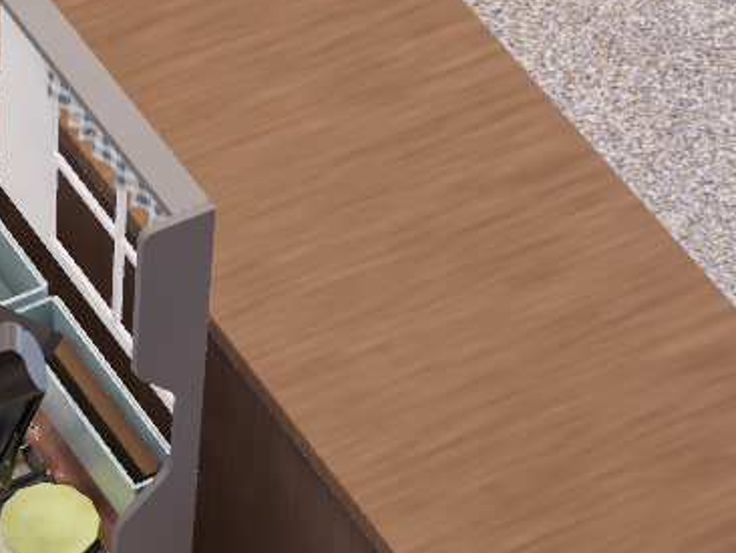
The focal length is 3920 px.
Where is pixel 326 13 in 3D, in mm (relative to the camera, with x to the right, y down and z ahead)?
(-43, -274, 4089)

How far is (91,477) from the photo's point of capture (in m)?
3.826

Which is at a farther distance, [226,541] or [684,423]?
[226,541]

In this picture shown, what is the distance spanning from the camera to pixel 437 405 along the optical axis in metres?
3.730

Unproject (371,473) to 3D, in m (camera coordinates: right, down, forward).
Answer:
(0.003, 0.184, 3.665)

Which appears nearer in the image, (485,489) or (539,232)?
(485,489)

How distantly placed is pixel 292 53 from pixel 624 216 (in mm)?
394

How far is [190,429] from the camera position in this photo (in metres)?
3.563

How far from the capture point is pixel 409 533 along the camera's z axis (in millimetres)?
3619

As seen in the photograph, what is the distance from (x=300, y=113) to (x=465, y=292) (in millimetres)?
287

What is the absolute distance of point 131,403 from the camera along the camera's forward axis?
3.676 metres

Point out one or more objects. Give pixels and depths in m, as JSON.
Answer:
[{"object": "yellow green plate", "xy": [35, 531], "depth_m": 3.728}]

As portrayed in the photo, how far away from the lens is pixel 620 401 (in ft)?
12.308

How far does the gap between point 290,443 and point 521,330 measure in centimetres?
25.2

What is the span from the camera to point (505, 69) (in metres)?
4.052

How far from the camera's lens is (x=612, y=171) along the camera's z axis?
12.999 feet

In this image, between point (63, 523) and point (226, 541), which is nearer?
point (63, 523)

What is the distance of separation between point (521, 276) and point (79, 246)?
49.9 cm
